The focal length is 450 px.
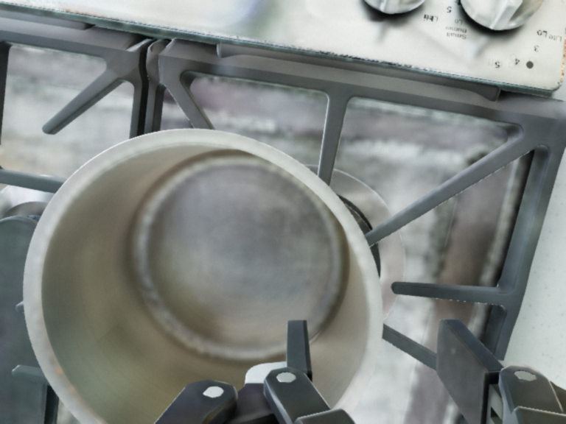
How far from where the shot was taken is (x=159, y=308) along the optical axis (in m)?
0.32

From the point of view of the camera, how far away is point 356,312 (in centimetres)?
24.8

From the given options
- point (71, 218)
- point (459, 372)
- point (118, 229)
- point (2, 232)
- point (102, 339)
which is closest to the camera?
point (459, 372)

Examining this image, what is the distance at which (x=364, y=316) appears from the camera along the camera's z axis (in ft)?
0.73

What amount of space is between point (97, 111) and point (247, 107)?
135 mm

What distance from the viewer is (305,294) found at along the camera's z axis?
0.31m

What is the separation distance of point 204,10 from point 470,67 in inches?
7.10

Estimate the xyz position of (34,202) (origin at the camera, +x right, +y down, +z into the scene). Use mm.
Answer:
(-216, -9, 392)

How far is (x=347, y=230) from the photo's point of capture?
20.0 cm

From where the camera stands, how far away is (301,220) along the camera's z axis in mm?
302

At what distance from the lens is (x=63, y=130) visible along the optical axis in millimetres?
393

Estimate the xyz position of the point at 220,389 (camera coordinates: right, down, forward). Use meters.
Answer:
(-0.016, 0.044, 0.112)

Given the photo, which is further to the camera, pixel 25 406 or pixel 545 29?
pixel 25 406

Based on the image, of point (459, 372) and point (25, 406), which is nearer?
point (459, 372)

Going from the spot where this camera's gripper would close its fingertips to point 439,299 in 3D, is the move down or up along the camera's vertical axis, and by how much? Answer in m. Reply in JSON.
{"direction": "down", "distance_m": 0.025}

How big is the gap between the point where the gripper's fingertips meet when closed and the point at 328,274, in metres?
0.14

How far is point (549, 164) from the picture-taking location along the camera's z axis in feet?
0.94

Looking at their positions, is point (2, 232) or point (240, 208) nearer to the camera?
point (240, 208)

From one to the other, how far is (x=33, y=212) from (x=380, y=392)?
0.35 m

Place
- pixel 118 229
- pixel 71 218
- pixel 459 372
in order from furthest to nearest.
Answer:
pixel 118 229, pixel 71 218, pixel 459 372

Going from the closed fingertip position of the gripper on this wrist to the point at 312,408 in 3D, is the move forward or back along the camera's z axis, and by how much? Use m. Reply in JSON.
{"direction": "back", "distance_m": 0.062}

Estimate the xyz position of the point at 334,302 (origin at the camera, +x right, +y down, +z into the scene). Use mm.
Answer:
(35, 61, 306)

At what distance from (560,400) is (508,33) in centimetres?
25.6

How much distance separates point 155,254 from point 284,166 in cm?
15.7

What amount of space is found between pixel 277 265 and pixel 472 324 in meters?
0.16

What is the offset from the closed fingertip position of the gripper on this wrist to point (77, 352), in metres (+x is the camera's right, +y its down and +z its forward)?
(-0.143, 0.028, 0.079)

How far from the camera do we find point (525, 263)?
11.72 inches
